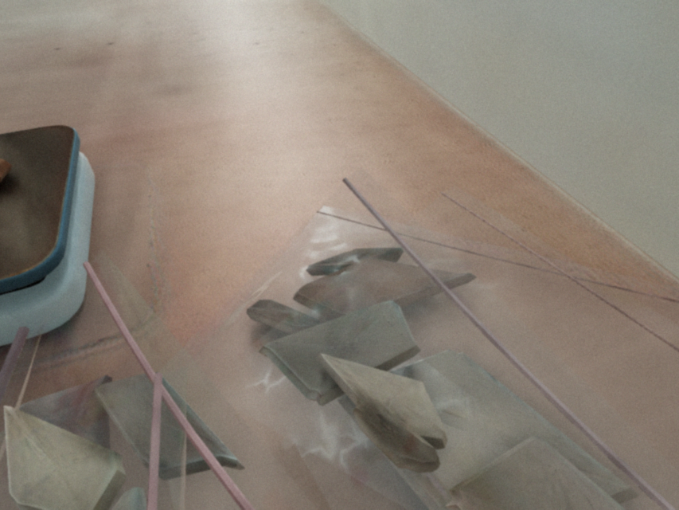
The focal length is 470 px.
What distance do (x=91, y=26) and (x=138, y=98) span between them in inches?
8.51

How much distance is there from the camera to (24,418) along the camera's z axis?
0.379 feet

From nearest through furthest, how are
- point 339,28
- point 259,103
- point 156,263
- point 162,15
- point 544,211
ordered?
point 156,263 → point 544,211 → point 259,103 → point 339,28 → point 162,15

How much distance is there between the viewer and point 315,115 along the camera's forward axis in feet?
1.078

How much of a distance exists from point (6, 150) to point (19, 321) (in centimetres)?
10.9

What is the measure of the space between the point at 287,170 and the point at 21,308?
148mm

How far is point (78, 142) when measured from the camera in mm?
250

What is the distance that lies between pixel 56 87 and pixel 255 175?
22.3 centimetres

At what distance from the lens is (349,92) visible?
0.357 metres

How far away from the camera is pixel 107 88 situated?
374 mm

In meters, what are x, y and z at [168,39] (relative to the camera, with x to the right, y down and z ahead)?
(-0.167, -0.211, 0.462)

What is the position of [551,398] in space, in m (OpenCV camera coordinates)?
(0.045, 0.030, 0.098)

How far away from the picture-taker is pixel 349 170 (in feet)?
0.895

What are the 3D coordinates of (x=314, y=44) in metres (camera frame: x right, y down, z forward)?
(-0.024, -0.199, 0.442)

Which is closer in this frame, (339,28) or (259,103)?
(259,103)

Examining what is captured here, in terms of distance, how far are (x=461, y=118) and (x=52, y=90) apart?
315mm

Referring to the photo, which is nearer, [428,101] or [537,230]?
[537,230]

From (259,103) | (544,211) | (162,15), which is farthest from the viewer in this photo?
(162,15)

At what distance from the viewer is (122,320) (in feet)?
0.415

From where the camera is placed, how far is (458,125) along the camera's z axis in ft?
1.021

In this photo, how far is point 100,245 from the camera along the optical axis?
0.228 m

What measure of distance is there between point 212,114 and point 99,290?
0.746ft

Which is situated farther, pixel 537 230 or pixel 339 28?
pixel 339 28
